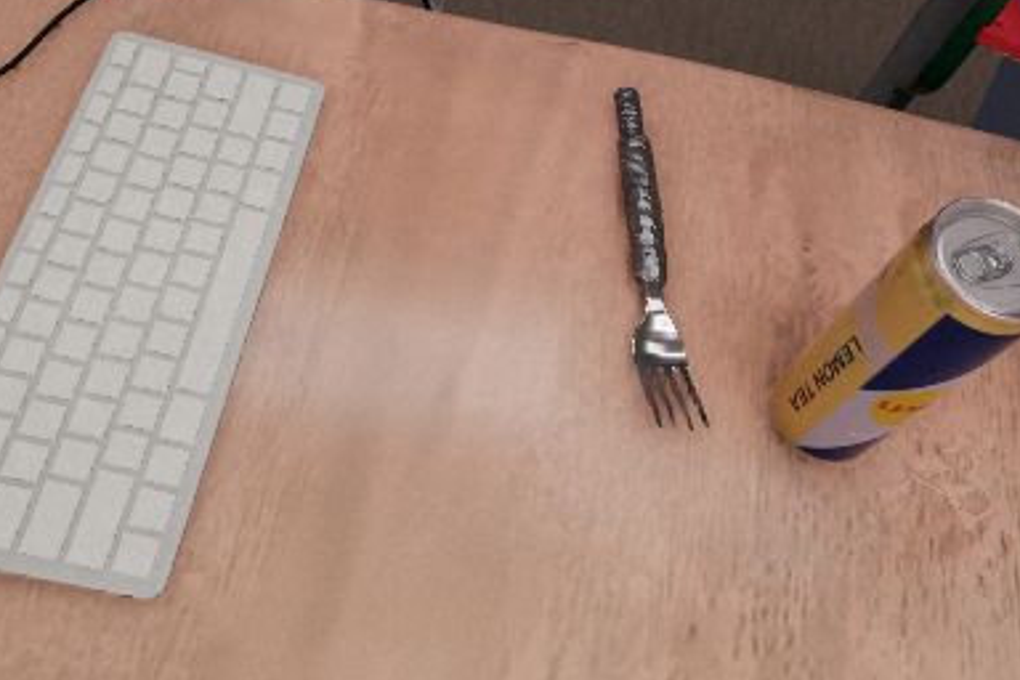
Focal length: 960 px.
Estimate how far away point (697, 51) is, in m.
1.593
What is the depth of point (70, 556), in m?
0.378
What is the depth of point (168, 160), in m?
0.468
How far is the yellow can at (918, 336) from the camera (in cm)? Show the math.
Physical span ≈ 5.0 cm
Edges: (870, 281), (958, 383)
Span in pixels = √((958 - 870)² + (383 - 281)²) = 135 px
Depth = focal length × physical span / span in pixels = 960 × 5.0 / 135 = 35.6 cm
